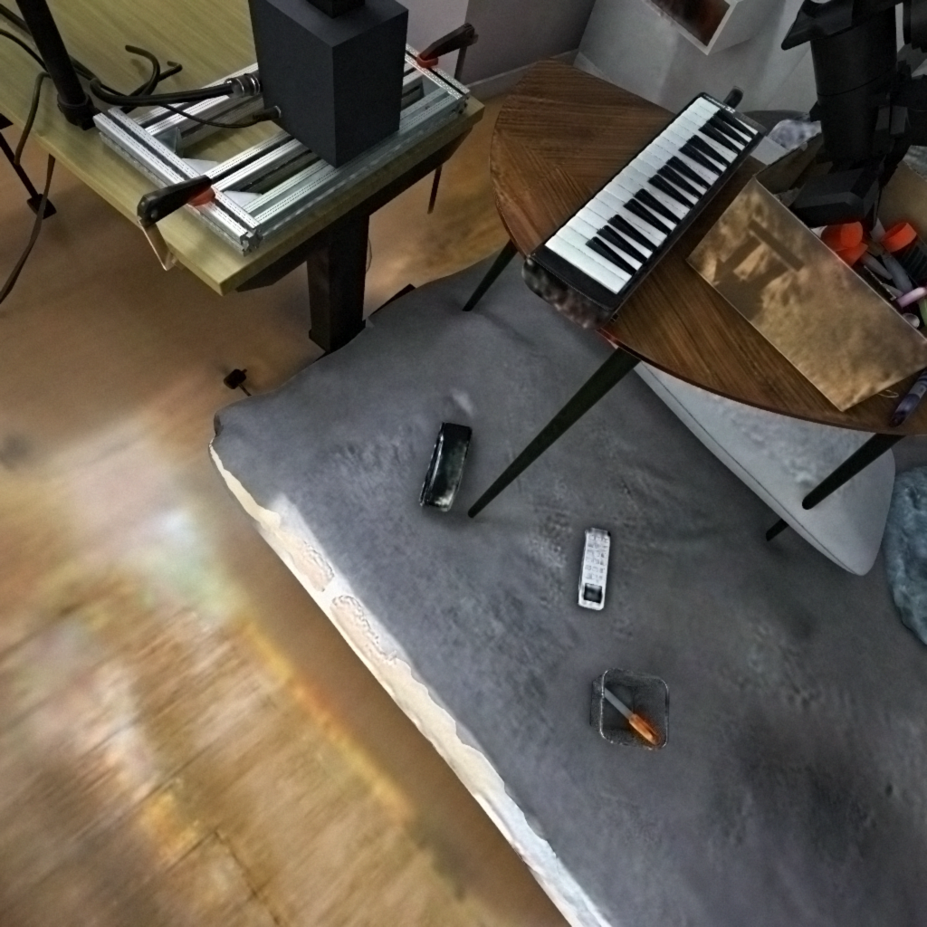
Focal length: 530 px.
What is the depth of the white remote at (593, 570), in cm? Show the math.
Real span ≈ 14.4 cm
Edge pixels: (589, 608), (599, 528)
Apparent span = sqrt((599 - 589)^2 + (608 - 528)^2) = 81 px
Distance from the camera = focal length * real span / apparent span = 530 * 14.4 / 81 = 94.2 cm
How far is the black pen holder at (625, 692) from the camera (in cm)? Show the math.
Real span ≈ 12.7 cm
Edge pixels: (590, 701), (668, 714)
Apparent span = sqrt((668 - 590)^2 + (714 - 701)^2) = 79 px
Distance from the camera = focal length * real span / apparent span = 530 * 12.7 / 79 = 85.2 cm
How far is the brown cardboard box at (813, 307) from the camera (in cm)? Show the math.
Real span ≈ 23.9 cm
Edge pixels: (746, 183), (864, 399)
Apparent span = sqrt((864 - 746)^2 + (399 - 183)^2) = 246 px
Distance from the camera = focal length * real span / apparent span = 530 * 23.9 / 246 = 51.5 cm
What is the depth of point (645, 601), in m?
0.932
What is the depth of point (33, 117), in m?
0.724
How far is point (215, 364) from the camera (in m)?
1.478
